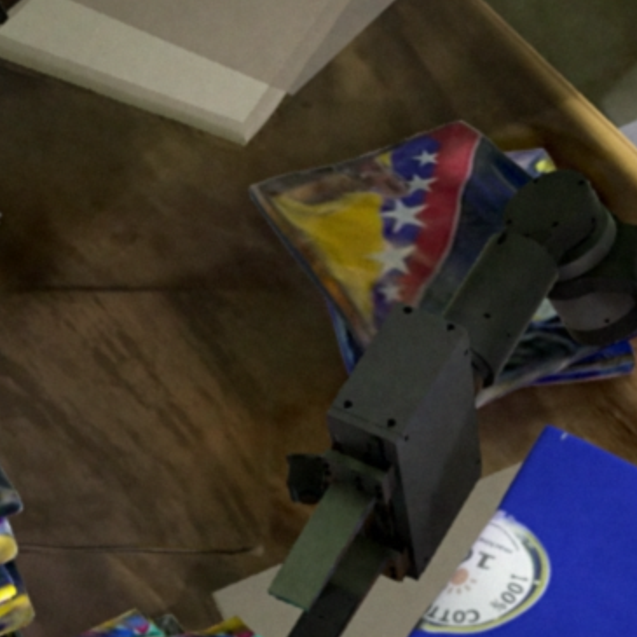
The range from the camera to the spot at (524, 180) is 1.58m.
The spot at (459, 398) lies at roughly 1.29m from the camera.
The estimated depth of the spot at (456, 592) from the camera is 1.18m.
